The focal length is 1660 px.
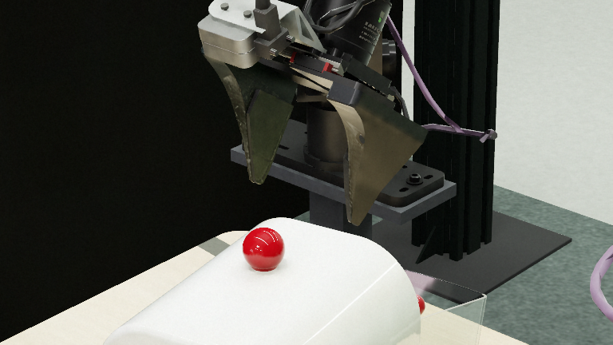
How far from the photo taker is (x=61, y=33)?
7.333 ft

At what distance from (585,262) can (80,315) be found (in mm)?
1610

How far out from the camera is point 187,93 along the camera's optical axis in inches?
97.14

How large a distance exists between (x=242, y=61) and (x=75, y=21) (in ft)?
3.969

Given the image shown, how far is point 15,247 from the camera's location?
229.0cm

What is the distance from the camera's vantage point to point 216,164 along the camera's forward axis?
100.25 inches

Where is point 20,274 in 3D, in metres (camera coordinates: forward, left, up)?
(2.310, 0.398, -0.142)

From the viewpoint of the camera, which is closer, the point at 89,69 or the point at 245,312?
the point at 245,312

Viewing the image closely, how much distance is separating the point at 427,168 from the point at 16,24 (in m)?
0.844

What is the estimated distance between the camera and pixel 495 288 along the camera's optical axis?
8.944ft

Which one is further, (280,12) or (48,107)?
(48,107)

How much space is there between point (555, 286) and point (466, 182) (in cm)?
22.6

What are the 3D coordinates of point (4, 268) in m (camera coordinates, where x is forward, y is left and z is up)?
(2.279, 0.415, -0.132)

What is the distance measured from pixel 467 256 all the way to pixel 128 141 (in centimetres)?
69.9

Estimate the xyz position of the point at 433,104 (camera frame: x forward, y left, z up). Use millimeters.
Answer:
(1486, -114, 61)

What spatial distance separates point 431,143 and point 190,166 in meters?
0.453

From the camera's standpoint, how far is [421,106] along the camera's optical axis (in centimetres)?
274.1

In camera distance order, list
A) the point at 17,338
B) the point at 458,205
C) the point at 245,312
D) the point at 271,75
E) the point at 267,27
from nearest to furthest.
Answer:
the point at 245,312 < the point at 267,27 < the point at 271,75 < the point at 17,338 < the point at 458,205

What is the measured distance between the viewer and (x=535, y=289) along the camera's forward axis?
8.944 ft

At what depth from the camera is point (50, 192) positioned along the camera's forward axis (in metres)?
2.316

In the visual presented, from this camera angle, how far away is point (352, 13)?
3.575 ft

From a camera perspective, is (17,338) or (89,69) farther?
(89,69)

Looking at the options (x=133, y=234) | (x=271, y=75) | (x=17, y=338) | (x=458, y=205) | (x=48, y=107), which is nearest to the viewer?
(x=271, y=75)
